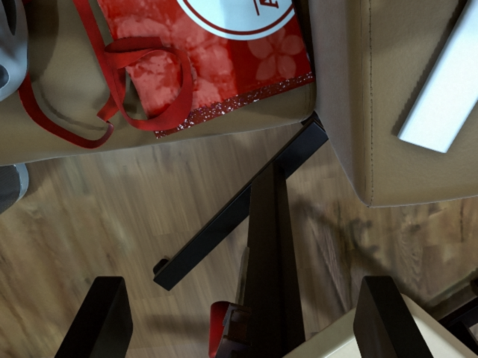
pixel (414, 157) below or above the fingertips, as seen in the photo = above
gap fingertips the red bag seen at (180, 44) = 35.7 cm
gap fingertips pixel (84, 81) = 42.6 cm
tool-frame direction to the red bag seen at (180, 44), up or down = up
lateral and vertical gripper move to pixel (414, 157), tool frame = 11.5 cm to the right / 2.0 cm down
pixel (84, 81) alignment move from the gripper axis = 19.3 cm to the left / 2.1 cm down
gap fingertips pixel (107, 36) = 41.4 cm
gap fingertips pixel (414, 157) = 18.3 cm
